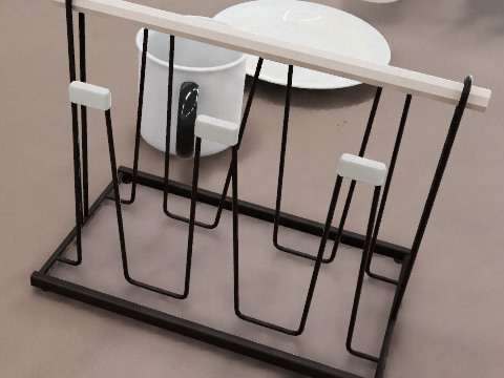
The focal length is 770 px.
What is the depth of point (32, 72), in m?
0.711
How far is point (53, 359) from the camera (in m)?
0.458
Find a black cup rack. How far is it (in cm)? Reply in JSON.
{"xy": [261, 263], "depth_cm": 53.5}
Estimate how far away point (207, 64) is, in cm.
66.7
